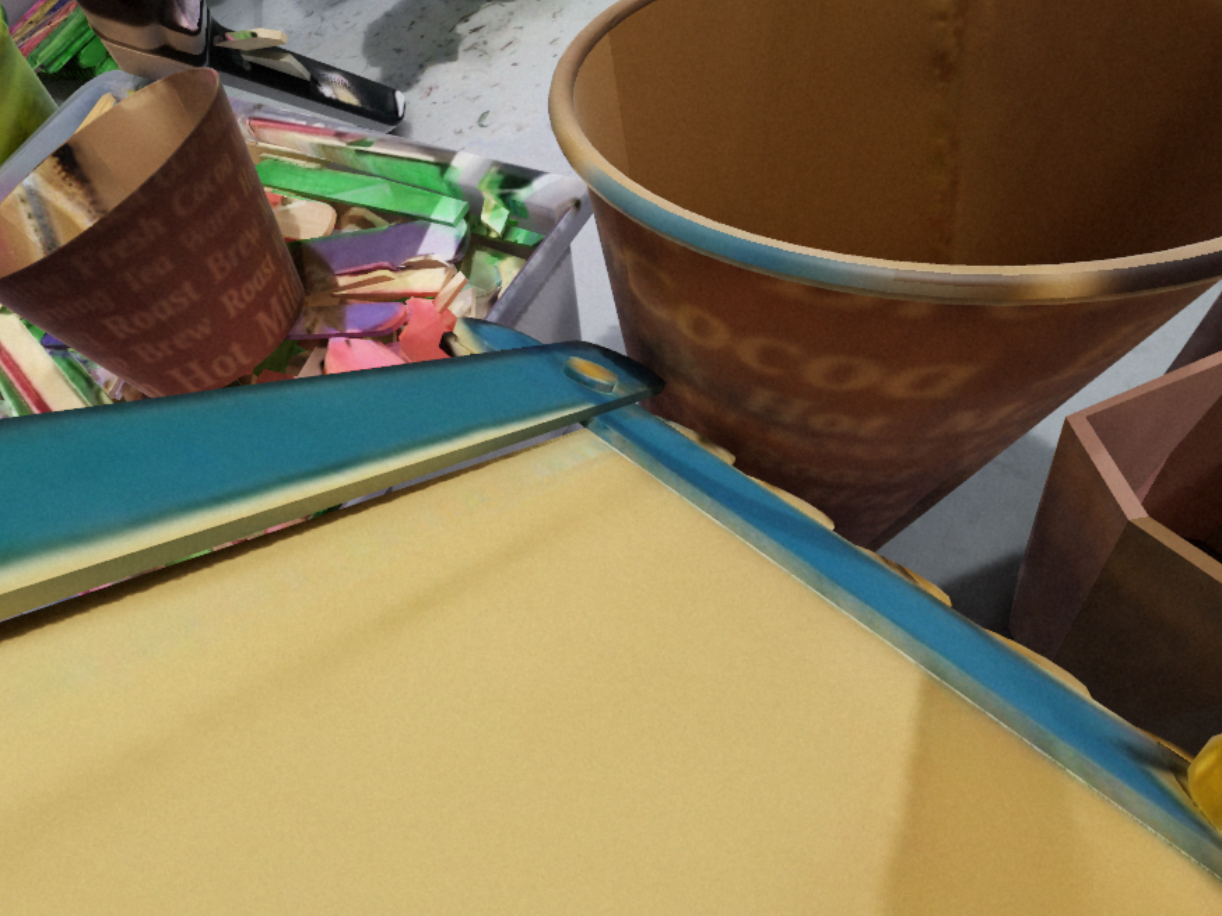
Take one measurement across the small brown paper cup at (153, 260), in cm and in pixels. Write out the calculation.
True size ≈ 7.9 cm
Endpoints: (64, 141), (240, 376)
Apparent size = sqrt((240 - 64)^2 + (376 - 141)^2) = 294 px
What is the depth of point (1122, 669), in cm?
9.1
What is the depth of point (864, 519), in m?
0.10
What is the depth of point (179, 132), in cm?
16.9
